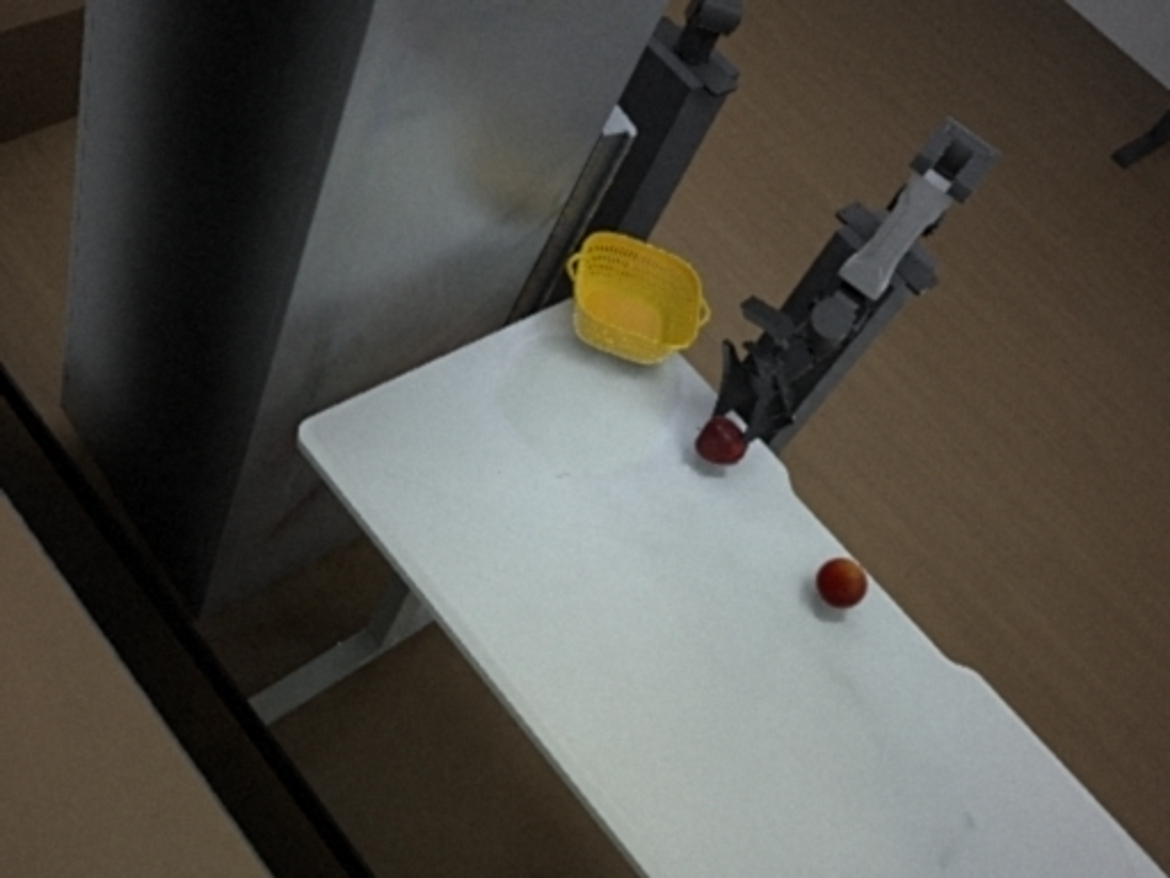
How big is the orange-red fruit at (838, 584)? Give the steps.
True span ~ 7.2 cm
Endpoints: (813, 584), (867, 584)
Apparent span = 867 - 813 = 54 px
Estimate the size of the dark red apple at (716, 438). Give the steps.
True span ~ 7.0 cm
Endpoints: (704, 426), (738, 461)
Apparent span = sqrt((738 - 704)**2 + (461 - 426)**2) = 49 px
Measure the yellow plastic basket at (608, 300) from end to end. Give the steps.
True span ~ 21.0 cm
Endpoints: (569, 276), (701, 325)
Apparent span = sqrt((701 - 569)**2 + (325 - 276)**2) = 141 px
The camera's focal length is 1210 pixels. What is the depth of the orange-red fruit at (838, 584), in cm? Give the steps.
Depth = focal length * true span / apparent span = 1210 * 7.2 / 54 = 161.3 cm
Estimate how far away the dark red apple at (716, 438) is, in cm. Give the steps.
Depth = focal length * true span / apparent span = 1210 * 7.0 / 49 = 172.9 cm
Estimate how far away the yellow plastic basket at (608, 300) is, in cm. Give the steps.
Depth = focal length * true span / apparent span = 1210 * 21.0 / 141 = 180.2 cm
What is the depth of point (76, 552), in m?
2.16
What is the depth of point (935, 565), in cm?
289.5
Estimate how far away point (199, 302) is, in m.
1.64
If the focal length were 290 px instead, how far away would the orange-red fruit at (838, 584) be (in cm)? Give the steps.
Depth = focal length * true span / apparent span = 290 * 7.2 / 54 = 38.7 cm
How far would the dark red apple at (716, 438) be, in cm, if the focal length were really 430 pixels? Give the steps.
Depth = focal length * true span / apparent span = 430 * 7.0 / 49 = 61.4 cm
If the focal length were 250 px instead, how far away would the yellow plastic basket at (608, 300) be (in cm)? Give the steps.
Depth = focal length * true span / apparent span = 250 * 21.0 / 141 = 37.2 cm
